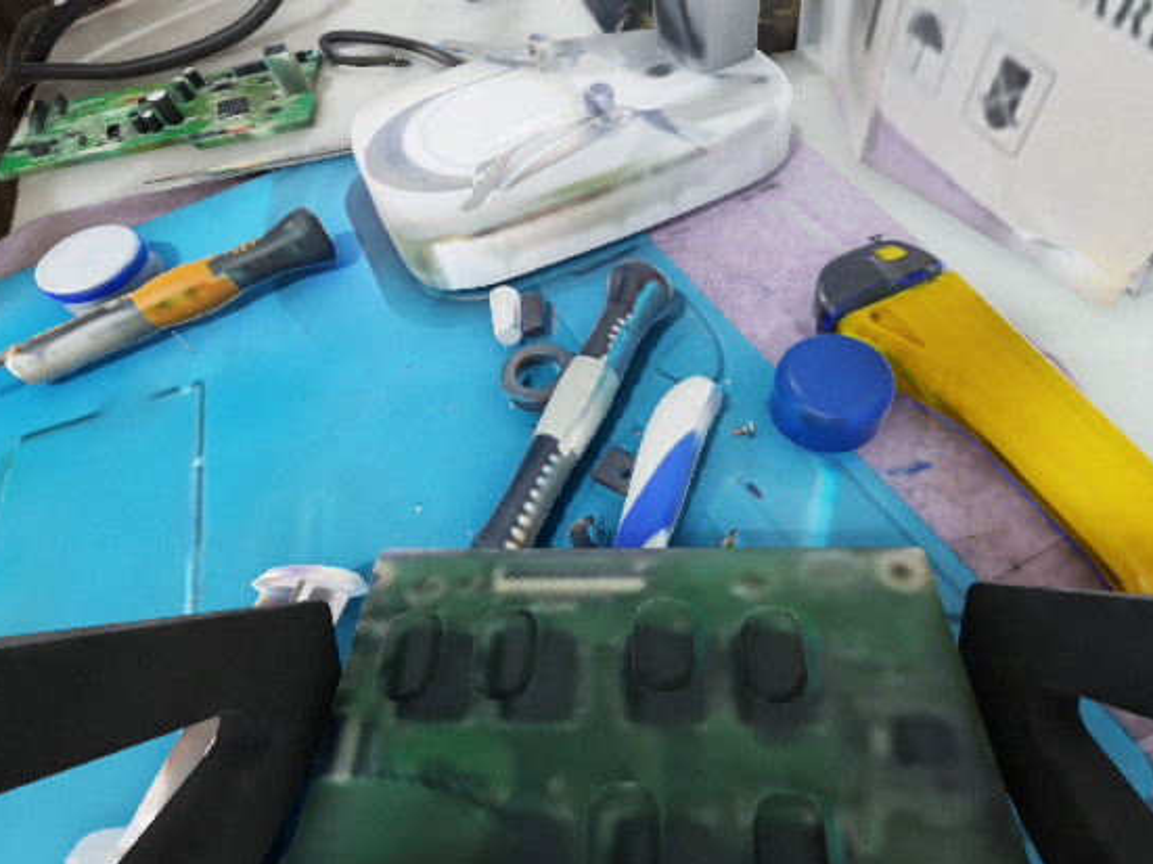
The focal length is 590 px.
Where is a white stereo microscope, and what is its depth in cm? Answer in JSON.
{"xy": [427, 164], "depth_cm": 18.9}
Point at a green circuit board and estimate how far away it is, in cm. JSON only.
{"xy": [153, 116], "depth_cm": 26.1}
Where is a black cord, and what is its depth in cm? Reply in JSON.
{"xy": [132, 65], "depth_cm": 29.3}
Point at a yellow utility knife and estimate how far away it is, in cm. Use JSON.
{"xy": [934, 346], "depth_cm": 15.3}
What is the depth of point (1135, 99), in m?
0.15
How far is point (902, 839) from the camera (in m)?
0.06
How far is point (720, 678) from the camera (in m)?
0.07
